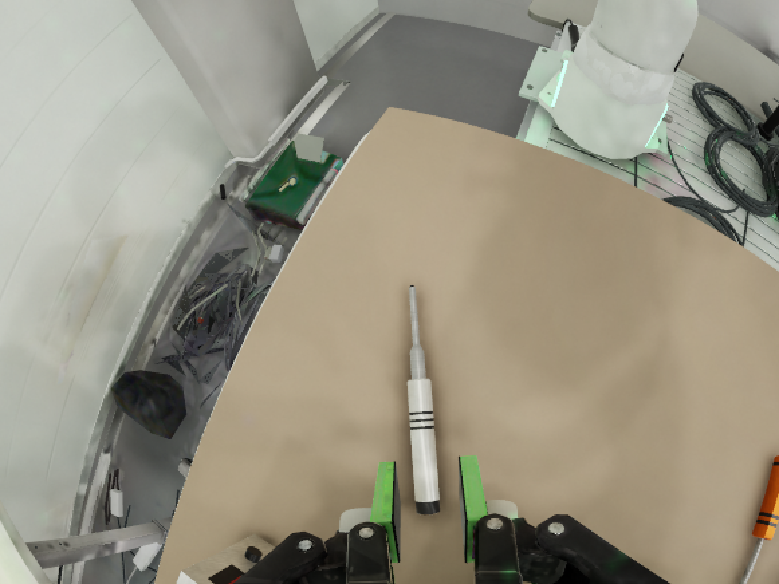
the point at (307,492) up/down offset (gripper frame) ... Down by 5cm
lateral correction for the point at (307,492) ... Left by 7cm
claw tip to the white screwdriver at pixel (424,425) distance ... 5cm
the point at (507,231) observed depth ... 24cm
